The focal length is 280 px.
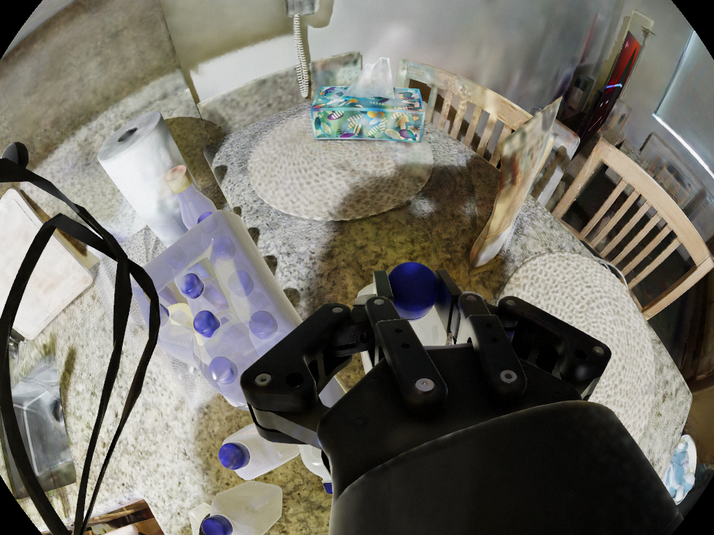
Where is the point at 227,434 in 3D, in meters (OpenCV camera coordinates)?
(-0.215, 0.277, 0.383)

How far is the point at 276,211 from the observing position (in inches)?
18.32

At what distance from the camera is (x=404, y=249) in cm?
42.0

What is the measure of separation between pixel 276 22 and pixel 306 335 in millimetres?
711

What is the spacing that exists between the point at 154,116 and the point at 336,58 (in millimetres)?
485

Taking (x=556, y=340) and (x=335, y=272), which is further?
(x=335, y=272)

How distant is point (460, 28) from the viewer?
73.3 centimetres

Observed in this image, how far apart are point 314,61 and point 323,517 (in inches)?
37.56

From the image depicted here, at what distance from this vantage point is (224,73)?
496 mm

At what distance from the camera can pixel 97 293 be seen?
51.7 centimetres

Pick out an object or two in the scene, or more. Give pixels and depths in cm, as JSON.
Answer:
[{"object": "wooden chair", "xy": [673, 213], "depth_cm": 38.3}, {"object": "translucent bottle", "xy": [258, 515], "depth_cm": 23.1}, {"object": "bag", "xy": [514, 182], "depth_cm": 28.8}, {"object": "placemat", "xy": [340, 180], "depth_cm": 49.2}, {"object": "tissue box", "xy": [379, 111], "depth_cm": 49.4}]

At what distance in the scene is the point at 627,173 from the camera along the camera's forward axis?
46.1cm

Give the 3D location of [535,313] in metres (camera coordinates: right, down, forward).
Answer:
(0.077, 0.020, 0.105)

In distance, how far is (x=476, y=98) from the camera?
579 millimetres

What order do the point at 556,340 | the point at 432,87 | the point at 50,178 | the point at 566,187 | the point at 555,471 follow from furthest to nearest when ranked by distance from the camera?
1. the point at 566,187
2. the point at 432,87
3. the point at 50,178
4. the point at 556,340
5. the point at 555,471

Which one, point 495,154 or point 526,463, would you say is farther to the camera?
point 495,154

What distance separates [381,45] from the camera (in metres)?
0.66

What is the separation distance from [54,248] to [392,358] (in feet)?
2.68
